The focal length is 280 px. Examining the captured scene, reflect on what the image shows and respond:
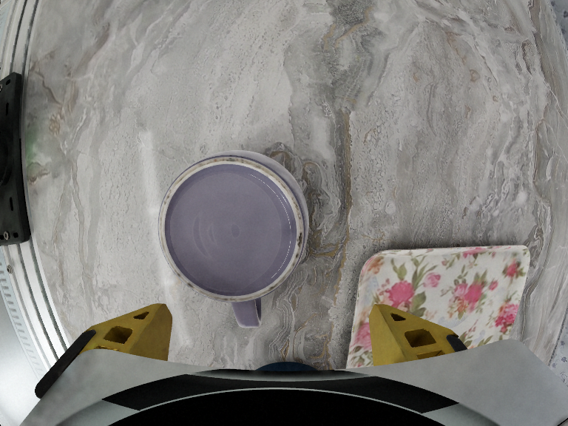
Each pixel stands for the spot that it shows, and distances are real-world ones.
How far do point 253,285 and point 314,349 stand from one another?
0.142 metres

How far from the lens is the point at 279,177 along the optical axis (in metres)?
0.127

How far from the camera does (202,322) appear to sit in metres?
0.229

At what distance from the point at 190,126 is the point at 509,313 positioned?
385 mm

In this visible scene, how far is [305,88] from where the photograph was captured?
204 millimetres

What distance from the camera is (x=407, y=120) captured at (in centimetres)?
20.9

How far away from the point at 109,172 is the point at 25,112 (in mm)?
154

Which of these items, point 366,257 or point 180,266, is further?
point 366,257

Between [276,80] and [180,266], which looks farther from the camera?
[276,80]

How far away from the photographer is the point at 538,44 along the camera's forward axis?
0.195 meters

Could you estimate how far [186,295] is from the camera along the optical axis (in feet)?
0.737

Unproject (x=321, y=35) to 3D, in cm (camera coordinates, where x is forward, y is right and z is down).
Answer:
(19.7, 3.1, -14.9)

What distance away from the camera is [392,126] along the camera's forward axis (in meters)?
0.209

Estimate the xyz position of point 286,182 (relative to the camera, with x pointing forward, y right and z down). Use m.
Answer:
(0.128, 0.001, -0.014)

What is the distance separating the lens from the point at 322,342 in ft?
0.769

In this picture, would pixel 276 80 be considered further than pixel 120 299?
No

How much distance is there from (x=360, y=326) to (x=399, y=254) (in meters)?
0.075
